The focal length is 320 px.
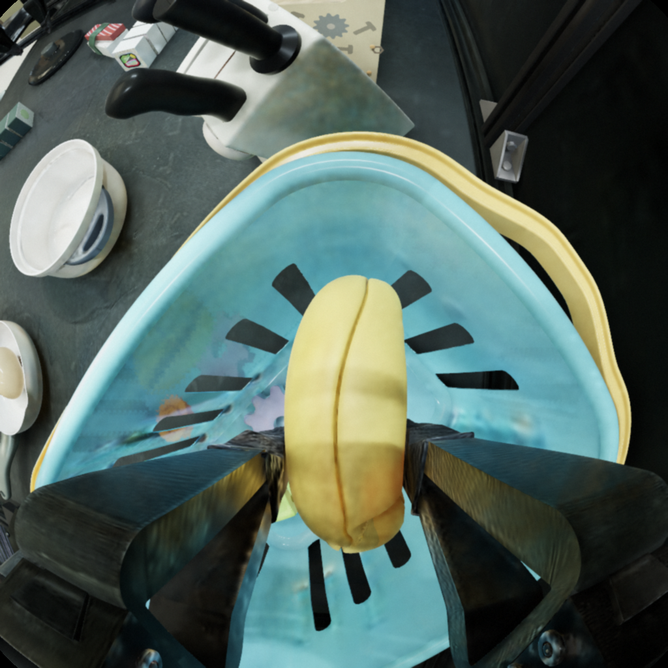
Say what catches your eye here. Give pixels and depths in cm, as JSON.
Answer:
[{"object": "yellow toy banana", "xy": [350, 376], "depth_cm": 7.0}, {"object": "white sushi slice", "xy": [157, 44], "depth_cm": 20.3}, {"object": "black utensil handle", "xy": [197, 15], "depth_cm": 5.1}, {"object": "toy knife", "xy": [186, 92], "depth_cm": 7.8}, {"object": "white block", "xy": [137, 49], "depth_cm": 18.5}, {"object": "cooking pot", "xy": [57, 238], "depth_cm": 21.3}]

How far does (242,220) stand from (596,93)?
188 mm

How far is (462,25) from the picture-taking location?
19.9 cm

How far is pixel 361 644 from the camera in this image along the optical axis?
0.11 metres

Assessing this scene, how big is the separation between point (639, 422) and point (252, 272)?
0.17m

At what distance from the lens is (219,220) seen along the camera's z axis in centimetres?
8.4

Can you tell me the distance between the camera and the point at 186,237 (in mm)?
215

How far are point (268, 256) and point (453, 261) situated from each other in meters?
0.07

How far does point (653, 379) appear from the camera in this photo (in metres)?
0.08

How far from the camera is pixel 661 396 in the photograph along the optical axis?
77 mm

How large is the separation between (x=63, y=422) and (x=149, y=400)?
4.1 cm

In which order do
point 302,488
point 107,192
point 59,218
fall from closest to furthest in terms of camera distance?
point 302,488
point 107,192
point 59,218

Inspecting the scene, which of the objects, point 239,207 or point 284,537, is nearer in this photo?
point 239,207

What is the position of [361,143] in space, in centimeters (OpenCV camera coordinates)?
(0.9, -6.4, 9.2)

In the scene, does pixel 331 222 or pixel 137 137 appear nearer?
pixel 331 222

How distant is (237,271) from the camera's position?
0.10 meters

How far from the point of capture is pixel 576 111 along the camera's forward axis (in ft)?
0.36

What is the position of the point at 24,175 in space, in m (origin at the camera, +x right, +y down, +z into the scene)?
(-0.377, -0.194, 0.218)
